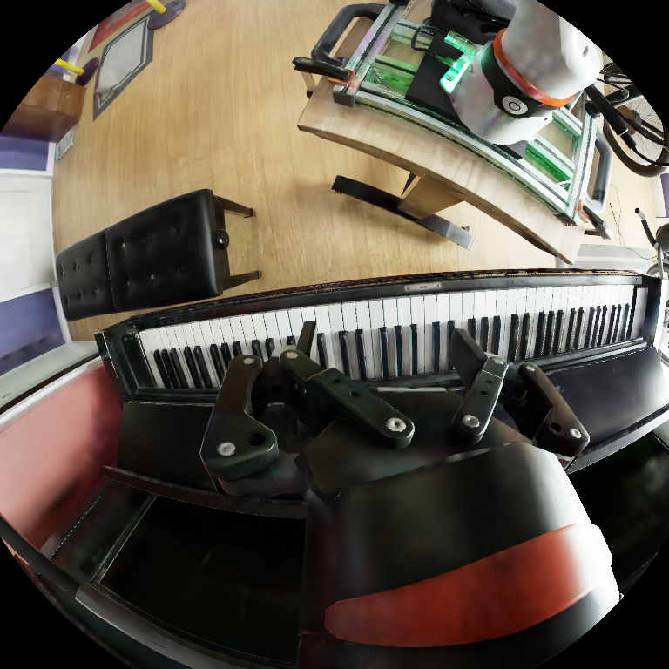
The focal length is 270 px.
- What's the additional depth of the piano bench at (157, 258) compared with point (185, 573)? Give it in centimetres. Roughly is fine. Tell me briefly.
- Depth difference is 46cm.
- Which of point (370, 395) and point (456, 300) is the camera farther from? Tell me briefly.
- Point (456, 300) is farther.
- I need to know which of point (480, 127) and point (420, 369) is farther from the camera. Tell me briefly.
- point (420, 369)
- Determine whether point (489, 335) is located at a distance greater than 70cm from the camera.
- Nope
- Let me know the depth of point (575, 442). Give it in centimetres. Roughly is fine. Tell me briefly.
- Around 7cm.
- What distance separates the piano bench at (157, 258) from point (489, 335)? Give it in centimetres. Roughly is fine. Tell me briefly.
- The distance is about 95cm.
